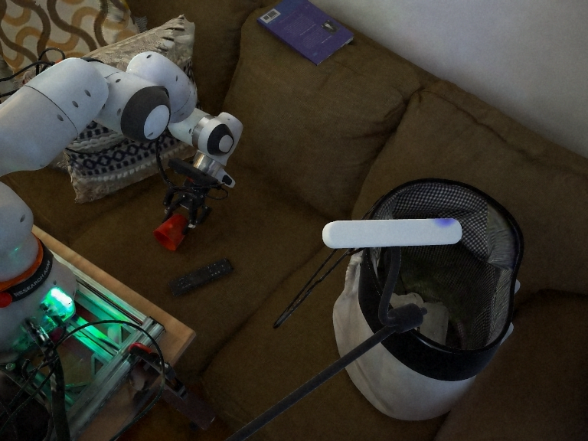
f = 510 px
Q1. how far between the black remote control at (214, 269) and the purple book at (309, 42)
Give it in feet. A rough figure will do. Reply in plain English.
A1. Going straight from the black remote control at (214, 269) to the purple book at (309, 42) covers 2 ft.

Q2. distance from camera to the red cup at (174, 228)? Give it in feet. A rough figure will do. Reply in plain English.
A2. Looking through the camera, the red cup at (174, 228) is about 5 ft away.

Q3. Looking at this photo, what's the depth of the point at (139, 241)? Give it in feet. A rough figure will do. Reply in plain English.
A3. The point at (139, 241) has a depth from the camera of 5 ft.

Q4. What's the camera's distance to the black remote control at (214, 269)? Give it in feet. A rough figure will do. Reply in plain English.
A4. The black remote control at (214, 269) appears at a camera distance of 5 ft.

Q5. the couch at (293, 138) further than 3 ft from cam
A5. yes

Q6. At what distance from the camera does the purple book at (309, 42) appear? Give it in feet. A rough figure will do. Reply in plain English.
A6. The z-distance from the camera to the purple book at (309, 42) is 5 ft.

